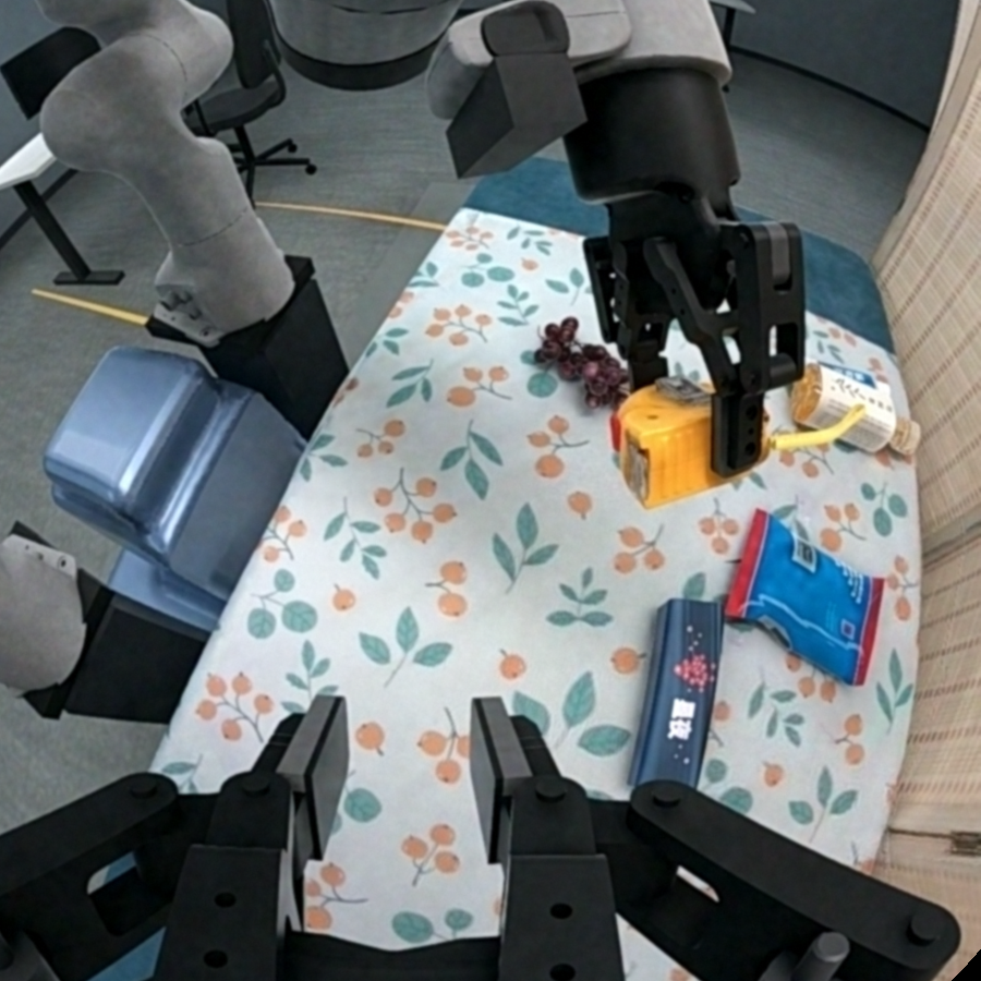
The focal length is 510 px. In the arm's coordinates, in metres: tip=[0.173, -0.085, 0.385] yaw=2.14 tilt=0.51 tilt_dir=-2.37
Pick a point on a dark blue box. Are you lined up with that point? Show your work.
Dark blue box: pixel (673, 665)
Where the gripper would land: (462, 723)
Error right in the image ≈ 0.172 m
Error up in the image ≈ 0.031 m
Image right, in the arm's axes = (cos(yaw), sin(yaw)) = (cos(2.14), sin(2.14)) = (-0.539, 0.842)
Image up, in the arm's axes = (-sin(yaw), cos(yaw)) = (-0.842, -0.539)
Move = error right * image right + error up * image up = 0.172 * (-0.539, 0.842) + 0.031 * (-0.842, -0.539) = (-0.119, 0.128) m
New position = tip + move = (0.173, -0.085) + (-0.119, 0.128) = (0.054, 0.043) m
Length of the move = sqrt((-0.119)^2 + 0.128^2) = 0.175 m
Lined up (within 0.02 m)? 0.175 >= 0.02, so no
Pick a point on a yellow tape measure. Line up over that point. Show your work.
Yellow tape measure: pixel (658, 455)
Where the gripper would land: (462, 723)
Error right in the image ≈ 0.093 m
Error up in the image ≈ 0.099 m
Image right, in the arm's axes = (cos(yaw), sin(yaw)) = (cos(2.14), sin(2.14)) = (-0.539, 0.842)
Image up, in the arm's axes = (-sin(yaw), cos(yaw)) = (-0.842, -0.539)
Move = error right * image right + error up * image up = 0.093 * (-0.539, 0.842) + 0.099 * (-0.842, -0.539) = (-0.133, 0.025) m
New position = tip + move = (0.173, -0.085) + (-0.133, 0.025) = (0.040, -0.060) m
Length of the move = sqrt((-0.133)^2 + 0.025^2) = 0.135 m
Lined up before the move (within 0.02 m)? 0.135 >= 0.02, so no
